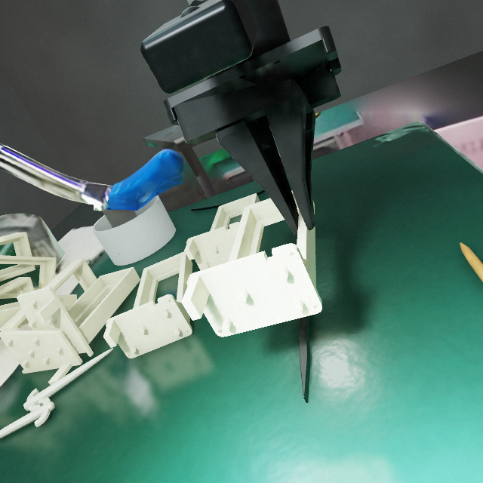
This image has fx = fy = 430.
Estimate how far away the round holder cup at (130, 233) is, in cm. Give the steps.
Physical size ≈ 9.2 cm
Opposite edges: (103, 247), (168, 214)
Apparent size = √((168 − 103)² + (247 − 214)²) = 73 px
Distance from the camera = focal length × physical size / apparent size = 430 × 9.2 / 73 = 54.2 cm
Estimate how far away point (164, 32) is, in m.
0.167
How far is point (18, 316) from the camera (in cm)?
40.7
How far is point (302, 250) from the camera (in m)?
0.245
